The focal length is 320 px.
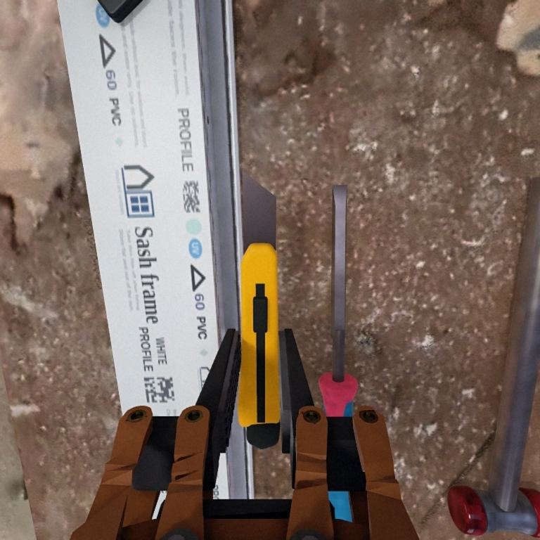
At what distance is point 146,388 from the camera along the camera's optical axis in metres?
0.218

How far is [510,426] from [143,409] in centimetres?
26.7

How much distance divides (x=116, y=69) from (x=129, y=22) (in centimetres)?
2.3

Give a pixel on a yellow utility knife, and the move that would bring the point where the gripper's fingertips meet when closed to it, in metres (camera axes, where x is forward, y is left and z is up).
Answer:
(256, 375), offset (0.000, 0.002, -0.015)

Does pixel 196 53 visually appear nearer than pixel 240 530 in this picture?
No

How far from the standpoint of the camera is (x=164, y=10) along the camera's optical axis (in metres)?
0.163

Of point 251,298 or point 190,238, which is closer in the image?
point 251,298

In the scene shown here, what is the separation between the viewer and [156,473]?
0.108 meters

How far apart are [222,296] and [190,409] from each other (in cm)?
12.6

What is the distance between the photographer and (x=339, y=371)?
0.236 m

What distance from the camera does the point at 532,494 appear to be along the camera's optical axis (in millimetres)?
260

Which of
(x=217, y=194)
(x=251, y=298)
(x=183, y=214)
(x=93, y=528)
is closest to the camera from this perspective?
(x=93, y=528)

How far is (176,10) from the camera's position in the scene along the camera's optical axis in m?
0.163

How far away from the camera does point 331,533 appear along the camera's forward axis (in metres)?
0.073

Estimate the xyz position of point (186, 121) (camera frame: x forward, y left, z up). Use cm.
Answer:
(17.6, 4.6, 8.1)

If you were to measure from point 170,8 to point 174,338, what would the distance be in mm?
183

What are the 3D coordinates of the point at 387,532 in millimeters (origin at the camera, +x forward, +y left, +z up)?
(73, -27, -60)

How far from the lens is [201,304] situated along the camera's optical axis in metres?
0.202
